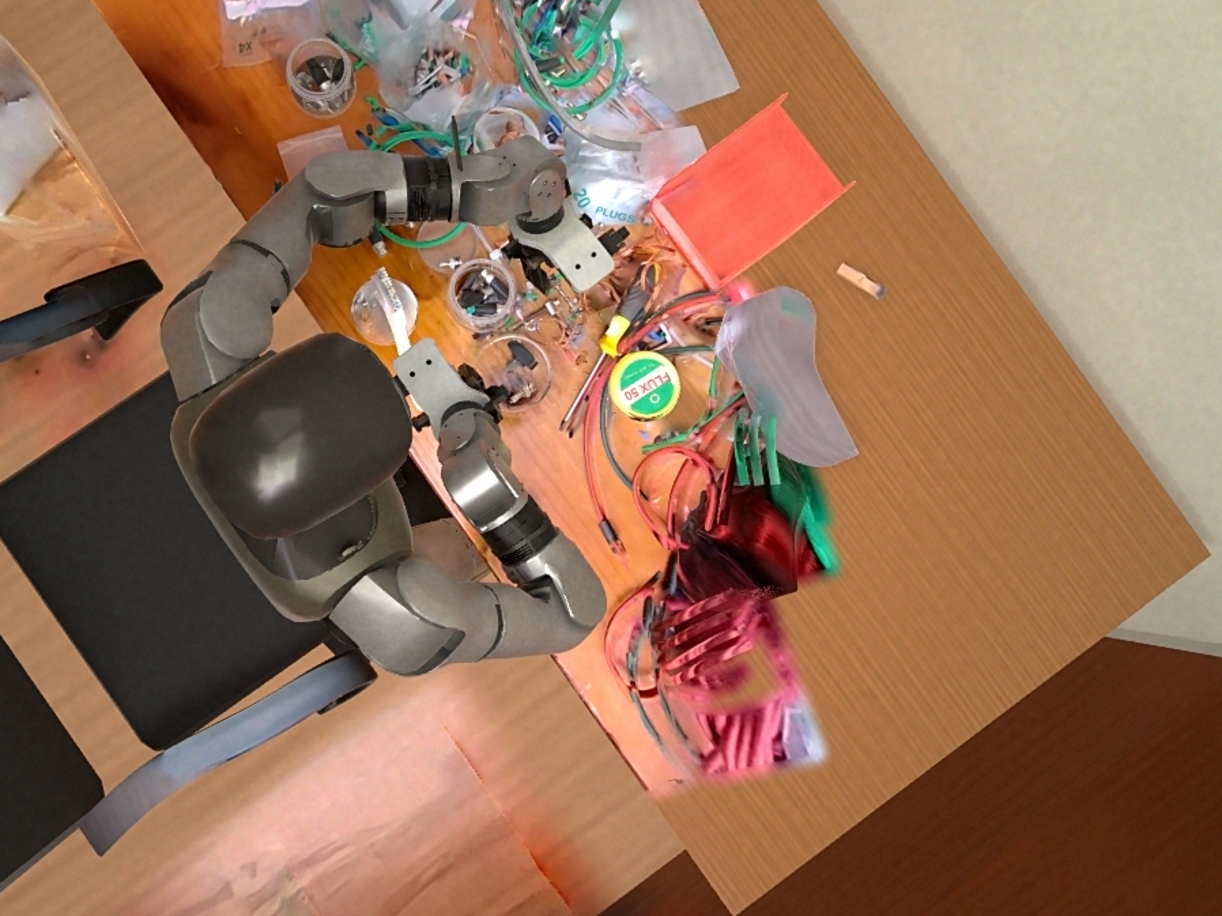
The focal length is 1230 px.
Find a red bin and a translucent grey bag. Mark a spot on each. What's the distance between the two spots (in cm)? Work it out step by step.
Red bin: at (766, 198), depth ≈ 134.1 cm
Translucent grey bag: at (766, 321), depth ≈ 127.5 cm
Offset across the image ≈ 14.3 cm
Depth offset = 134.1 - 127.5 = 6.6 cm
Straight-line distance = √(offset across the image² + depth offset²) = √(14.3² + 6.6²) = 15.7 cm
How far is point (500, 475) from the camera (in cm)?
108.3
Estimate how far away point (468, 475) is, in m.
1.07
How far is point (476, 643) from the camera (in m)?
1.00
